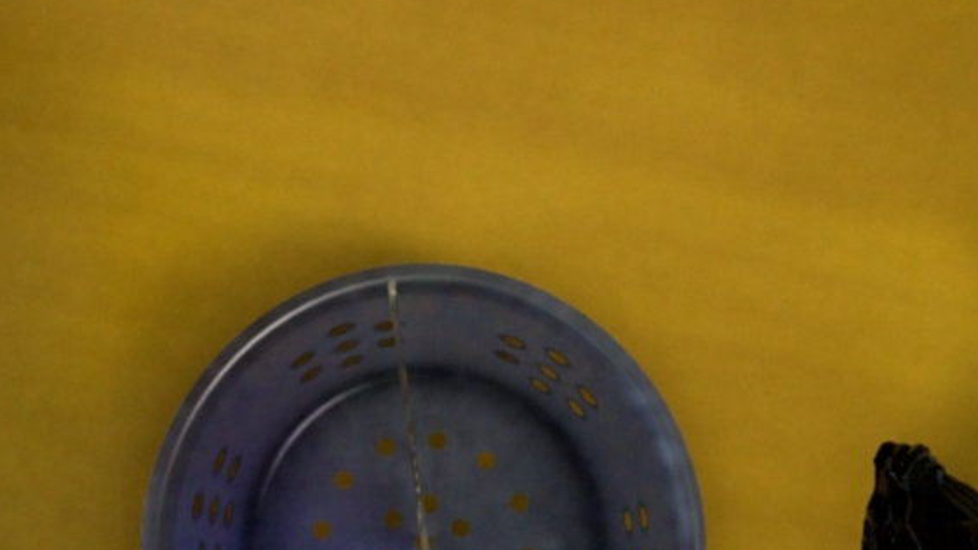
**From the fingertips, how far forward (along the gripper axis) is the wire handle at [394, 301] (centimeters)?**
4.3 centimeters.

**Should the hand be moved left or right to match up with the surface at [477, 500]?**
Right.

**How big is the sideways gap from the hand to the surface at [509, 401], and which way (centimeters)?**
Right: 1.6 centimeters.

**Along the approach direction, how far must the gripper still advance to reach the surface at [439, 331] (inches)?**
2.1 inches.

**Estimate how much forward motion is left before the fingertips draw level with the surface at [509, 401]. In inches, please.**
2.3 inches.

